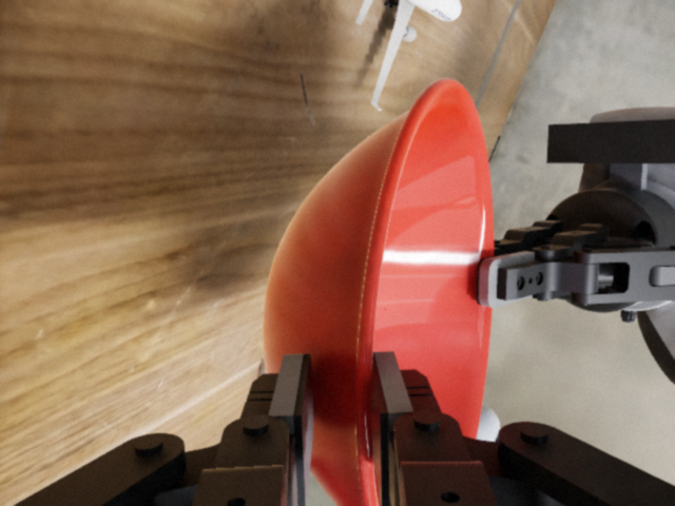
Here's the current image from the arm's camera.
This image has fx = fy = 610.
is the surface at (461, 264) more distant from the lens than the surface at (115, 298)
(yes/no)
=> yes
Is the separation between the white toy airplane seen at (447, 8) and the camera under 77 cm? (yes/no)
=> yes
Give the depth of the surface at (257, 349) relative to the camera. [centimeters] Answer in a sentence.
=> I'd estimate 37.1 cm.
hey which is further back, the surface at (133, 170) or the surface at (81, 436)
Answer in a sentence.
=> The surface at (81, 436) is deeper.
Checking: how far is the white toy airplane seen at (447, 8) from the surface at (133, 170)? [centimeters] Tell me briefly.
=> About 21.8 cm.
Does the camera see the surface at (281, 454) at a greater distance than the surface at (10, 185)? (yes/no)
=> no
